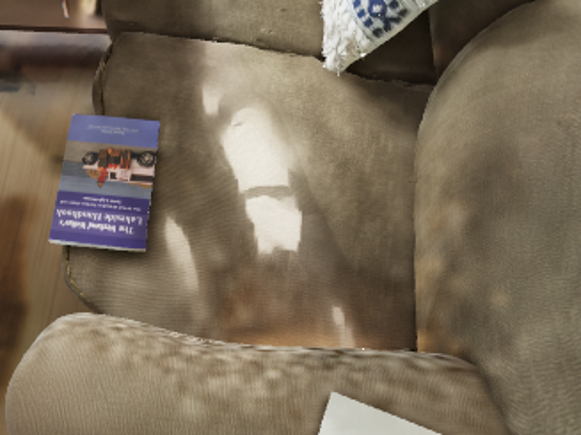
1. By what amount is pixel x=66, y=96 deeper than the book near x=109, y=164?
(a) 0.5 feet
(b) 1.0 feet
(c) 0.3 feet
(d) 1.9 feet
(d) 1.9 feet
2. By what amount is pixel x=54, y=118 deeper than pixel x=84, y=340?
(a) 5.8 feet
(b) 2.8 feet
(b) 2.8 feet
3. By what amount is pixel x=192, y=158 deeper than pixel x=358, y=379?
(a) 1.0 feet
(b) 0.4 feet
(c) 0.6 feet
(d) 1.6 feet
(a) 1.0 feet
